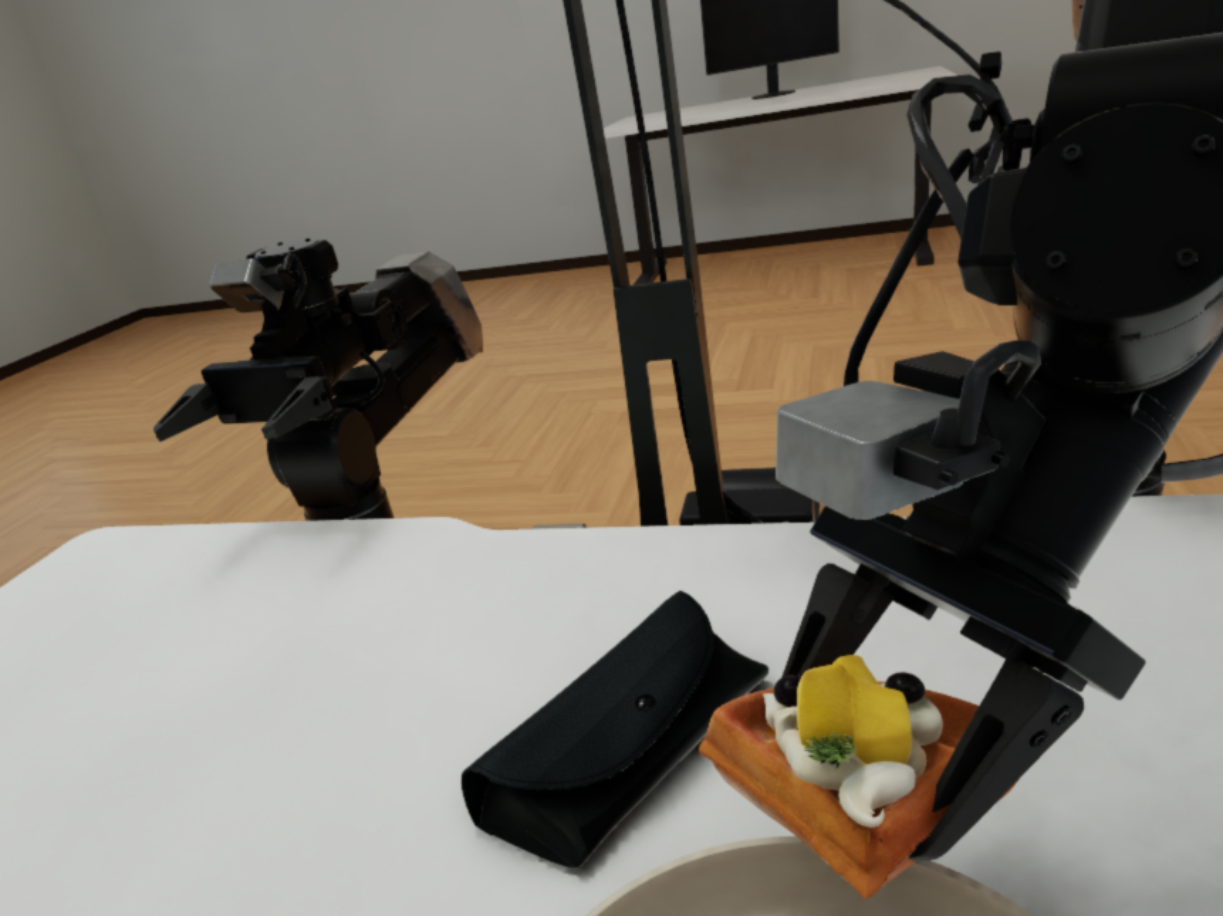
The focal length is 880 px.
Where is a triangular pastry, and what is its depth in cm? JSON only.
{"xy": [891, 753], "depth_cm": 28.5}
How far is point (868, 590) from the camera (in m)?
0.33
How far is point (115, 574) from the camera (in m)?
0.75
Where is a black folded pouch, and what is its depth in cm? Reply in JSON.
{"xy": [668, 689], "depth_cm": 44.3}
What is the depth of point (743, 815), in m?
0.41
